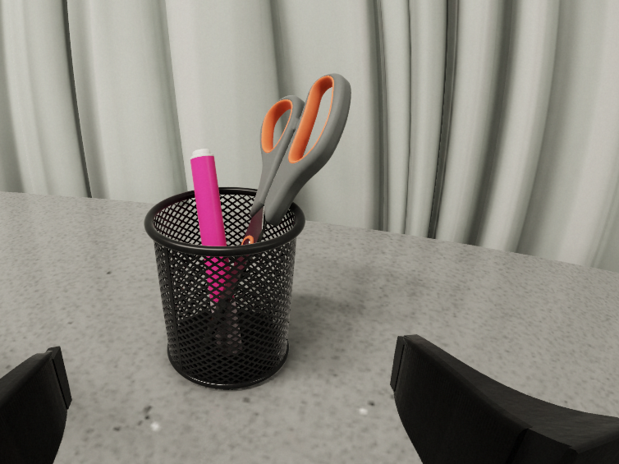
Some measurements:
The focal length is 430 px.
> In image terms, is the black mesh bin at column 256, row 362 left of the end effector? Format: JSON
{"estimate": false}
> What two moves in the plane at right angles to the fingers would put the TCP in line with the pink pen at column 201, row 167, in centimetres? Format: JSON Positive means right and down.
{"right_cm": -1.3, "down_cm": -3.1}
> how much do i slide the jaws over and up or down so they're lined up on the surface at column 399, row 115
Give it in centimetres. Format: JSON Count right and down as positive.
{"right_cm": 18.9, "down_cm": -6.4}
